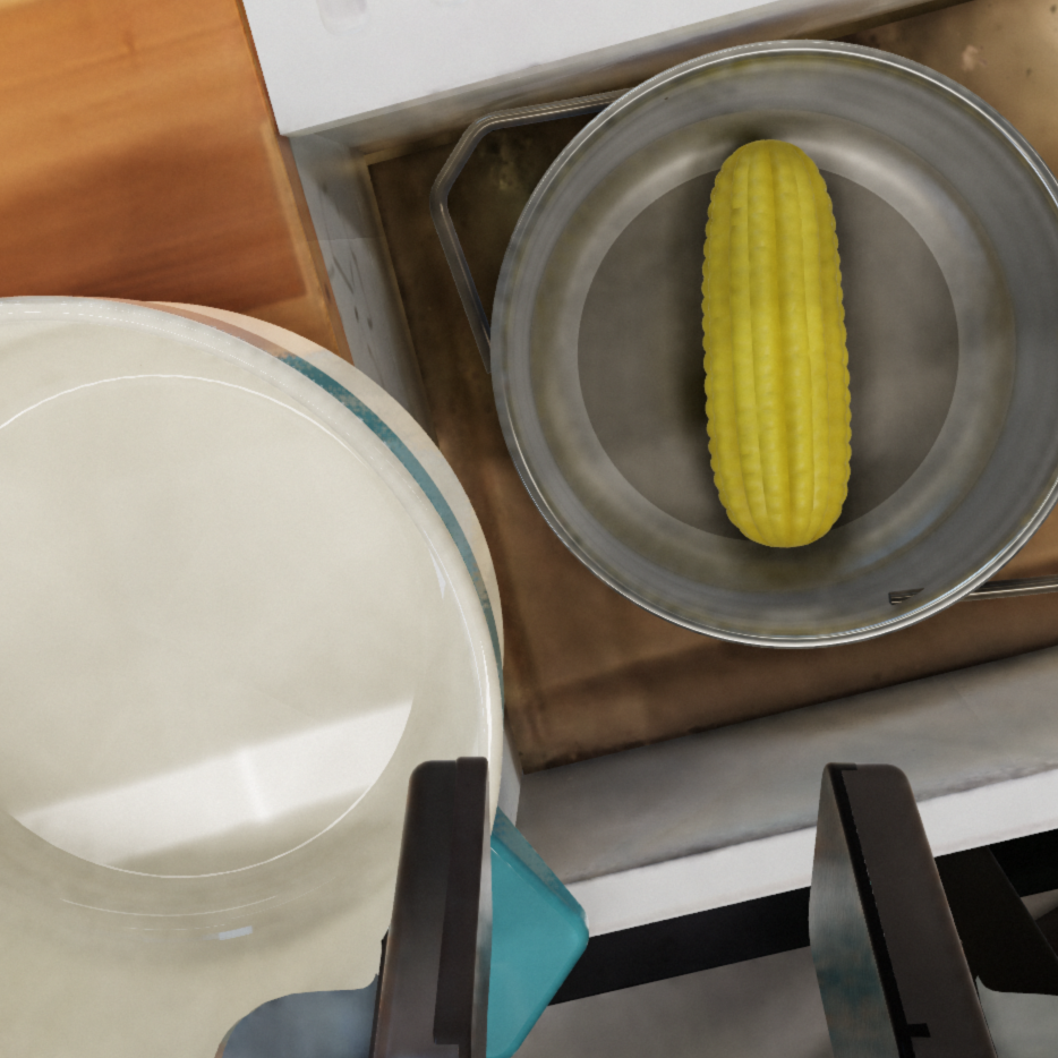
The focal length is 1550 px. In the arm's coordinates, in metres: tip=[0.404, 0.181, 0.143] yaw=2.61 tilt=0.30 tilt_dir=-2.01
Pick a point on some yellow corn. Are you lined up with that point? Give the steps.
Yellow corn: pixel (770, 198)
Where the gripper would land: (615, 472)
Error right in the picture: about 0.033 m
Error up in the picture: about 0.065 m
Picture right, in the arm's axes = (cos(yaw), sin(yaw)) = (cos(2.61), sin(2.61)) = (-0.862, 0.507)
Picture up, in the arm's axes = (-sin(yaw), cos(yaw)) = (-0.507, -0.862)
Move = error right * picture right + error up * picture up = 0.033 * (-0.862, 0.507) + 0.065 * (-0.507, -0.862) = (-0.061, -0.039) m
Target = tip + move = (0.404, 0.181) + (-0.061, -0.039) = (0.343, 0.142) m
Length of the move = sqrt((-0.061)^2 + (-0.039)^2) = 0.072 m
Lined up (within 0.02 m)? 0.072 >= 0.02, so no
